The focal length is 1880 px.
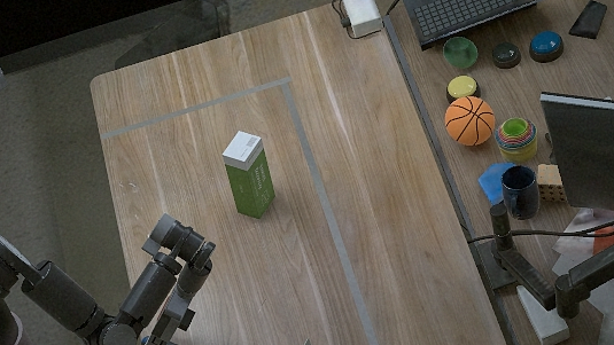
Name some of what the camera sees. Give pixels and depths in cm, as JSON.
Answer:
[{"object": "dark blue mug", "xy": [520, 193], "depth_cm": 406.7}, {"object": "orange basketball", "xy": [460, 122], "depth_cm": 424.8}]

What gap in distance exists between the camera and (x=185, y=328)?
388.7cm

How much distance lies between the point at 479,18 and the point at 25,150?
183.8 centimetres

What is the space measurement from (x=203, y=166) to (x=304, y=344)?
66.0cm

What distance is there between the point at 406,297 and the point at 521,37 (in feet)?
2.80

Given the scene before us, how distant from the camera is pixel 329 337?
3.96 metres

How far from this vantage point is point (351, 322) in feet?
13.05

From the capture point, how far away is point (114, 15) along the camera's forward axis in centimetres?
221.2

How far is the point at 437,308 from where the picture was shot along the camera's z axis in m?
3.95

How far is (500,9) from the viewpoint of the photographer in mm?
4578

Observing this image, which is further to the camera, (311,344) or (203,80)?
(203,80)

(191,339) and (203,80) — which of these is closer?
(191,339)

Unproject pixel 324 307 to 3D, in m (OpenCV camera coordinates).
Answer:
(0.037, 0.290, 4.021)

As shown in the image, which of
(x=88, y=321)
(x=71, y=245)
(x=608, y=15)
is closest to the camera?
(x=88, y=321)

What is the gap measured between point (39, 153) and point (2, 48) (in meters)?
3.64

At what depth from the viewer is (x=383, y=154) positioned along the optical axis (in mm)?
4287

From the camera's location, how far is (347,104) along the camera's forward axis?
442.0cm

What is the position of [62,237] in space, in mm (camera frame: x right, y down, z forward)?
(-723, 194, 5553)
